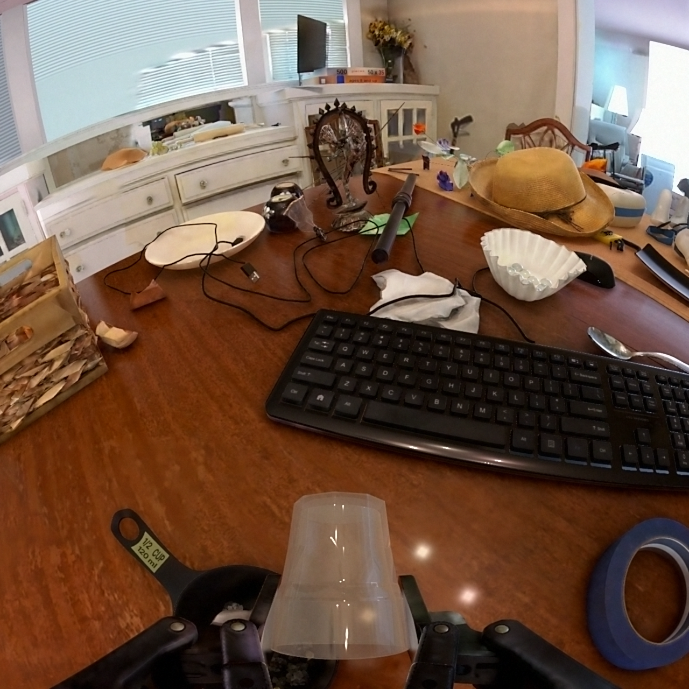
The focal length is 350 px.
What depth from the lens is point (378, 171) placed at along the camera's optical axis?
0.931 m

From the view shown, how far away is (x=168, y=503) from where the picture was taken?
23.1cm

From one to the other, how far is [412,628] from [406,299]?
321 mm

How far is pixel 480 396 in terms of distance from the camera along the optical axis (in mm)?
274

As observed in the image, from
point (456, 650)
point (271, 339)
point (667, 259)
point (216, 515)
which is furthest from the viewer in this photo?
point (667, 259)

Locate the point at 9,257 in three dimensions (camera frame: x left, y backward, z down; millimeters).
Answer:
(1571, -1097, -410)

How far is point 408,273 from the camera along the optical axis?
47.2 centimetres

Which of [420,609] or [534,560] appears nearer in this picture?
[420,609]

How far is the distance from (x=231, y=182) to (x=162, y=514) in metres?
1.653

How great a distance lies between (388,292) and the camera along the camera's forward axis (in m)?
0.387

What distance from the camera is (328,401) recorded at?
0.284 meters

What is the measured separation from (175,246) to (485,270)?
536mm

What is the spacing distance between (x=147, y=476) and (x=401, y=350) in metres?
0.250

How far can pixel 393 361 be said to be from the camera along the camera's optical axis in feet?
1.021

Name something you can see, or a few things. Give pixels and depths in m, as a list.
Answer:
- small translucent cup [319, 611]: 0.091 m
- spiky arched ornament [352, 215]: 0.589 m
- white wooden furniture [155, 198]: 1.429 m
- blue tape roll [599, 602]: 0.135 m
- straw hat [535, 185]: 0.550 m

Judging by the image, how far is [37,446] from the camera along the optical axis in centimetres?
26.5

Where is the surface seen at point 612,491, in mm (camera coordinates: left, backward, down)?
(-213, -208, 116)
